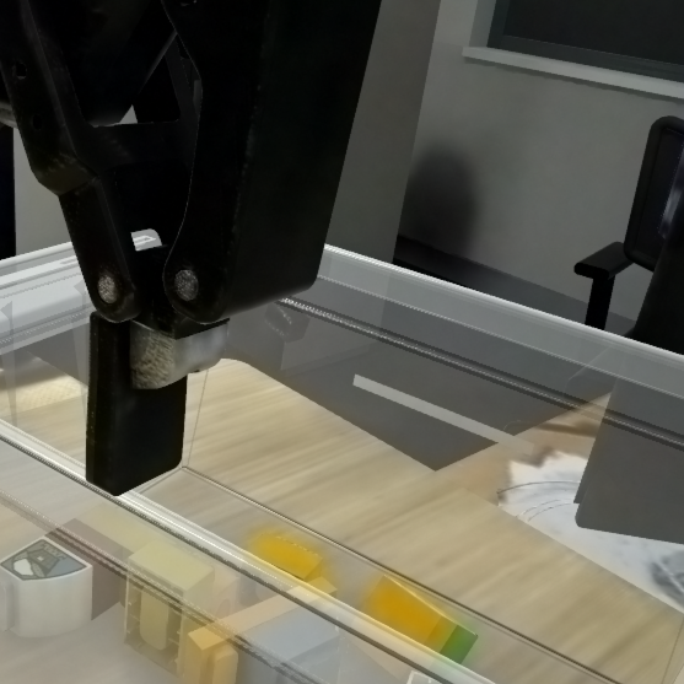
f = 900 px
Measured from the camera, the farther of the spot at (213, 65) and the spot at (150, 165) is the spot at (150, 165).
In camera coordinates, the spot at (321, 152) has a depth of 14.8 centimeters.
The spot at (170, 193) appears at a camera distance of 17.1 centimeters.
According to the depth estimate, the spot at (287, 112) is 13.6 centimeters from the camera.
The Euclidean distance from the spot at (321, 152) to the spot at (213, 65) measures 2.4 centimeters.
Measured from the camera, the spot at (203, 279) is 14.3 centimeters away.
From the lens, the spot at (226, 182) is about 13.6 centimeters away.
